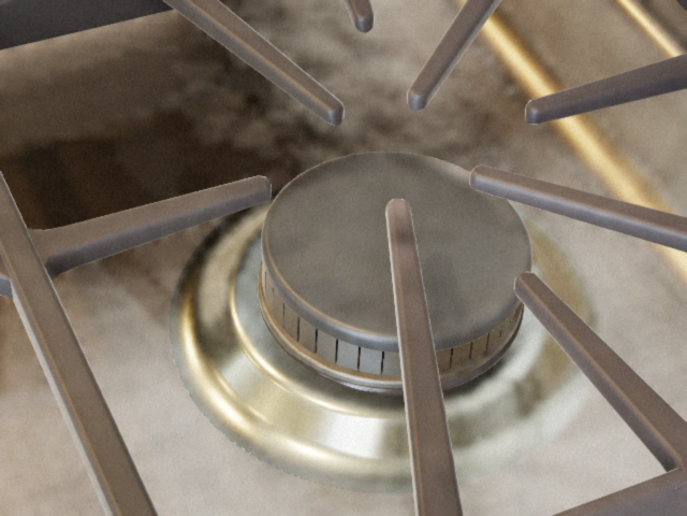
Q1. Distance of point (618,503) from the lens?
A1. about 39.3 centimeters

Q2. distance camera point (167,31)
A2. about 64.0 centimeters

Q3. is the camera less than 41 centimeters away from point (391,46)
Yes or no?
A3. no

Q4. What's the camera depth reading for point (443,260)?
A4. about 50.1 centimeters

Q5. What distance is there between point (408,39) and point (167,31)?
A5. about 9.4 centimeters

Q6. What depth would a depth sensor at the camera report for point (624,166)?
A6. about 58.3 centimeters

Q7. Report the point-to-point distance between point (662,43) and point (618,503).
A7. about 22.9 centimeters

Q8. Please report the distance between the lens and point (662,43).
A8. about 57.4 centimeters

